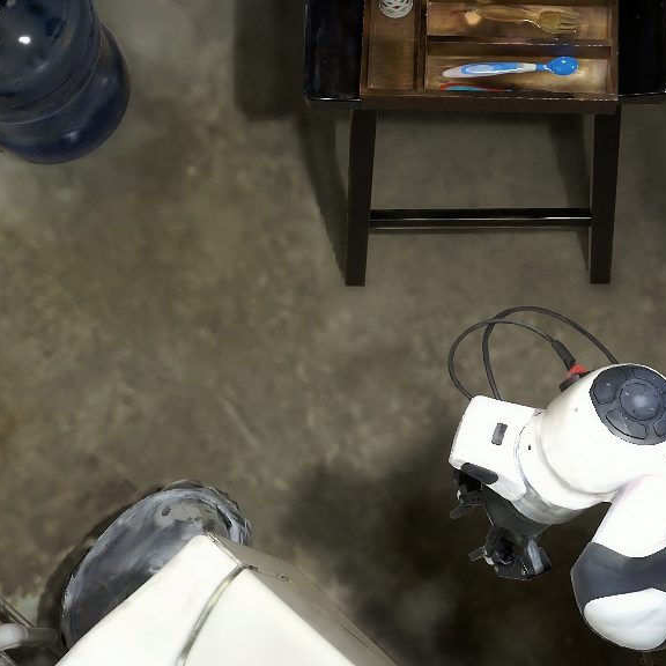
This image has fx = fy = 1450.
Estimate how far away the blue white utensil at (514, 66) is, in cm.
176.7
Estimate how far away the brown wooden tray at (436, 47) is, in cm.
173.8
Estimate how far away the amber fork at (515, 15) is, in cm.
180.9
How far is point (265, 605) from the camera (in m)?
1.514
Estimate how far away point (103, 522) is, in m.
2.384
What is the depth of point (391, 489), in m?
2.372
